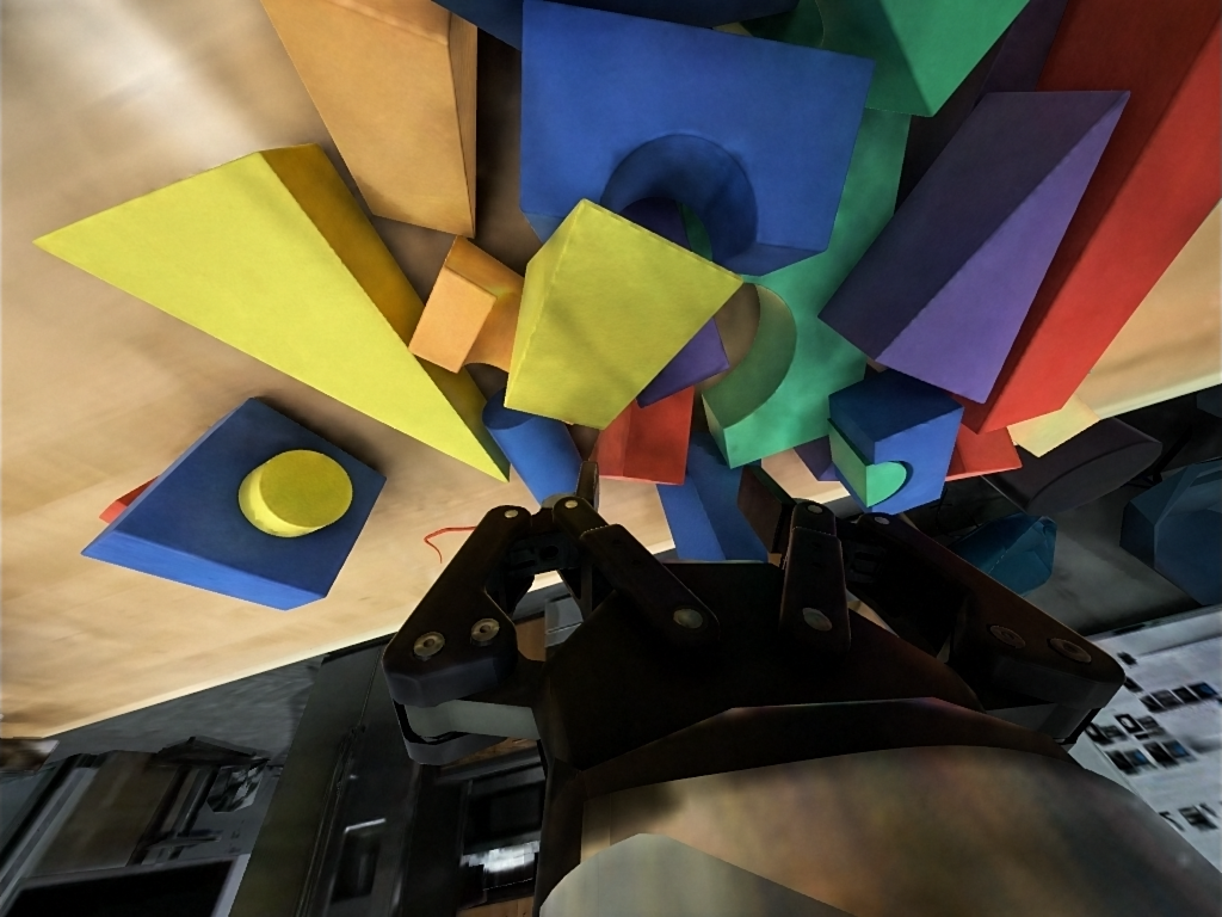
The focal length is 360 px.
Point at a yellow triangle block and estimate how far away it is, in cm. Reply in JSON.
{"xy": [263, 262], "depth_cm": 11.3}
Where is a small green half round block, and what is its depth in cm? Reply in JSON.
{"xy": [886, 479], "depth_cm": 18.2}
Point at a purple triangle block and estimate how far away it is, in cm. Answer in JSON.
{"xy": [979, 278], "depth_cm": 11.2}
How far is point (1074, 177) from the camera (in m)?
0.095
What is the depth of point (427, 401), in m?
0.156
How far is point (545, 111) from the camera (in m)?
0.077
